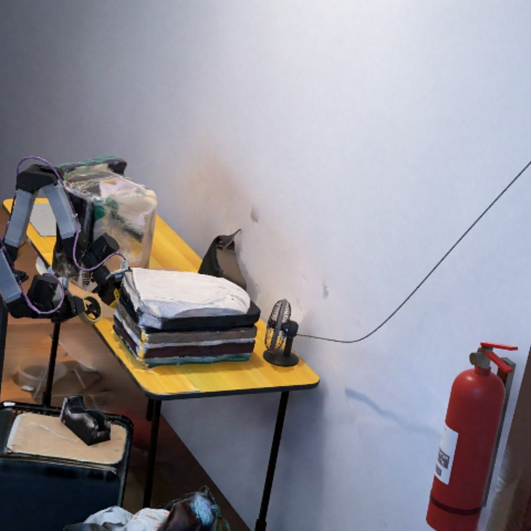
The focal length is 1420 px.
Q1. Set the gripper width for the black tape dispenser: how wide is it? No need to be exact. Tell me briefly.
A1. 0.1 m wide.

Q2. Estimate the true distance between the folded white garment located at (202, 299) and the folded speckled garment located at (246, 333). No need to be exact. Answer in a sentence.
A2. I get 0.2 m.

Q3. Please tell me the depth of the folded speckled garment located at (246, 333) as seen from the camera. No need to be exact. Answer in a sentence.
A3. The camera is 4.2 m from the folded speckled garment located at (246, 333).

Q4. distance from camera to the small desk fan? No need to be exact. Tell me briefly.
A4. Depth: 4.3 m.

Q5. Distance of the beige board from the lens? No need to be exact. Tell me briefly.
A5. 4.0 m, roughly.

